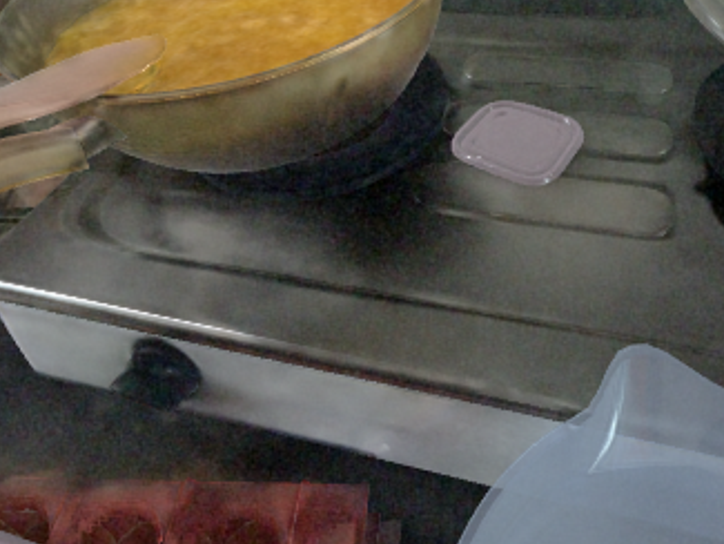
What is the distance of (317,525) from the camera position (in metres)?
0.218

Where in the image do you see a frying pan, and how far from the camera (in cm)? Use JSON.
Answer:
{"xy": [230, 130], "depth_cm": 30.1}

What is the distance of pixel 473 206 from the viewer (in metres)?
0.349

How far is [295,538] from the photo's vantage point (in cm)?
21.3

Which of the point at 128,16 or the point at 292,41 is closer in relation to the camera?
the point at 292,41

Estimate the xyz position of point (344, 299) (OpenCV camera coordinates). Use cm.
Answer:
(-0.9, 1.5, 31.4)

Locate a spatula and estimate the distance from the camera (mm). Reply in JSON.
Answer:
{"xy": [81, 88], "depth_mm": 280}

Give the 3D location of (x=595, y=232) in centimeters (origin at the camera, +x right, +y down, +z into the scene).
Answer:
(14.1, -2.3, 31.9)

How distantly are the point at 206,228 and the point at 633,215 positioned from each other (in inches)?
10.75

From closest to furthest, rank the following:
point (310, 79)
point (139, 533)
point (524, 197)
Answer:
point (139, 533) < point (310, 79) < point (524, 197)

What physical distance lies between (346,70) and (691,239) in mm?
219

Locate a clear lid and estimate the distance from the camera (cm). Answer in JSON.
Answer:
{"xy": [524, 146], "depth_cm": 37.7}

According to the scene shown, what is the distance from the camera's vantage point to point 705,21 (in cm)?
22.7

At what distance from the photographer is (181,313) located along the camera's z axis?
1.078 feet

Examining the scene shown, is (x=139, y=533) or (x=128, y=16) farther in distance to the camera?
(x=128, y=16)

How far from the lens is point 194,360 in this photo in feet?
1.136

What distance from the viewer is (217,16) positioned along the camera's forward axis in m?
0.402

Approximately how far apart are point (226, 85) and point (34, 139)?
0.091 metres

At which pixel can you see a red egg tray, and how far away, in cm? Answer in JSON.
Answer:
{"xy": [163, 502], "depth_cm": 23.7}

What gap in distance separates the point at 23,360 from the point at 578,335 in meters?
0.429

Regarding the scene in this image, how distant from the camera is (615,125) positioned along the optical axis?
377 millimetres
